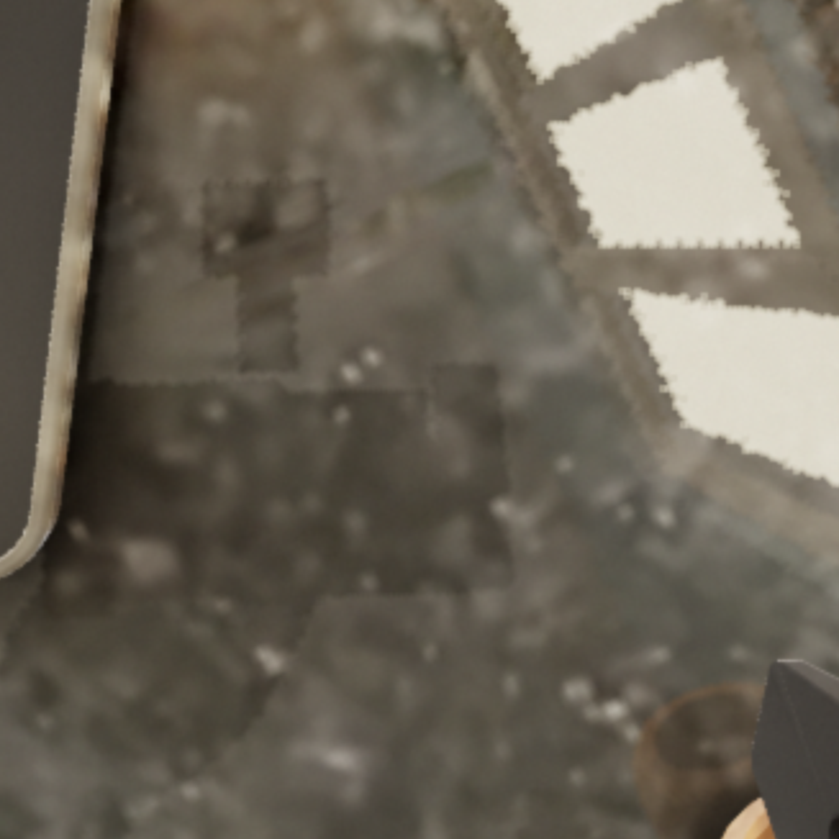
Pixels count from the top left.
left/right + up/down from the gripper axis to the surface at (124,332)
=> 0.029 meters to the left and 0.015 meters up
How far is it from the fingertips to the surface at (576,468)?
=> 0.080 meters
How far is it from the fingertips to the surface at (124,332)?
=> 0.080 meters
